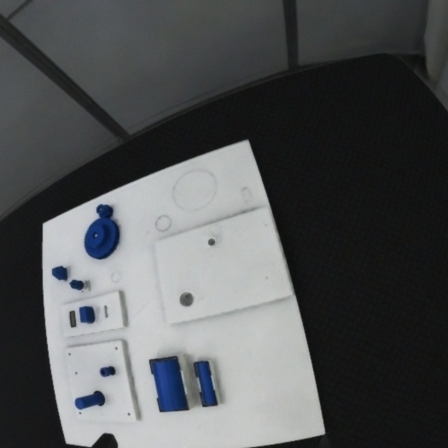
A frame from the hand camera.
How far is the large blue cylinder at (166,383) from where the fingertips are? I need it in cm. No need to be exact. Tell me briefly. -> Close to 21 cm.
The distance from the gripper fingertips to the large blue gear at (110,229) is what? I need it in cm. No need to be exact. Tell me briefly. -> 35 cm from the fingertips.
Give me the fingertip distance to the blue peg at (93,401). I need it in cm. No need to be exact. Answer in a sentence. -> That's about 30 cm.
lateral offset of the surface at (167,318) from the gripper fingers? I need it in cm. No need to be exact. Tell me briefly. -> About 6 cm left.
How much do the fingers need to go left or right to get in line with the surface at (351,247)? I need it in cm. No need to be exact. Tell me briefly. -> For the surface at (351,247): 16 cm right.
Range to the thin blue rod at (208,390)? I need it in cm. No need to be exact. Tell me briefly. -> Depth: 29 cm.
Move the end effector until it points at the surface at (427,200) — how far in each direction, sideways and vertical? I need it in cm. No need to be exact. Answer in a sentence. -> Go 27 cm right and 6 cm up.
How far ahead of the fingertips, along the gripper's axis, is the surface at (167,318)? I need it in cm. No need to be exact. Tell me briefly. -> 22 cm or so.
